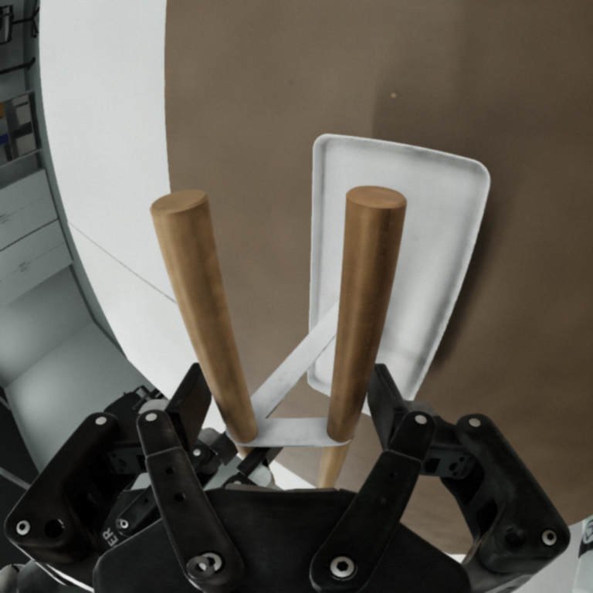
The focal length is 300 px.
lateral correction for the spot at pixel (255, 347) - Left.
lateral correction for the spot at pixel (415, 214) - Right.
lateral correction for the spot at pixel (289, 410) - Left.
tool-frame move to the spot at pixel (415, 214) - 7.4 centimeters to the right, 7.5 centimeters up and 4.8 centimeters forward.
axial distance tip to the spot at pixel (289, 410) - 30.4 centimeters.
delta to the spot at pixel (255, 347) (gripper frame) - 6.0 centimeters to the left, 13.2 centimeters down and 28.7 centimeters forward.
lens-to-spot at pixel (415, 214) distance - 16.4 centimeters.
